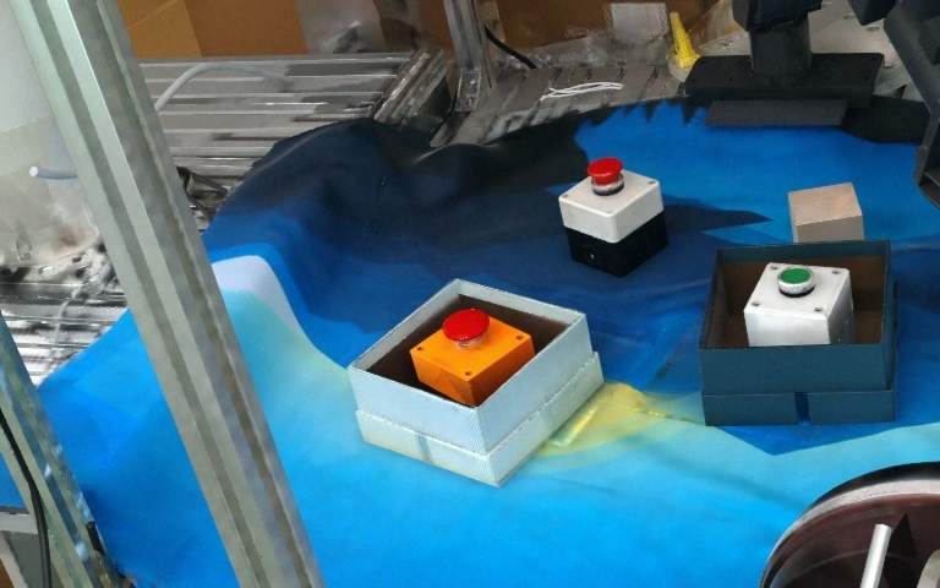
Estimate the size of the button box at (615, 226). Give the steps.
Actual size ≈ 11.1 cm
Endpoints: (601, 158), (626, 275)
Size in pixels = √((626 - 601)² + (275 - 158)²) = 120 px
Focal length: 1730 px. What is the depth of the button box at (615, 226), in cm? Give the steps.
Distance from the camera = focal length · actual size / size in pixels = 1730 · 11.1 / 120 = 160.0 cm
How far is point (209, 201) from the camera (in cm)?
178.1
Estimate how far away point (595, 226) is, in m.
1.599
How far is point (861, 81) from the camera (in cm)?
174.5
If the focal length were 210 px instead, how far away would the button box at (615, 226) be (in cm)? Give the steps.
Distance from the camera = focal length · actual size / size in pixels = 210 · 11.1 / 120 = 19.4 cm
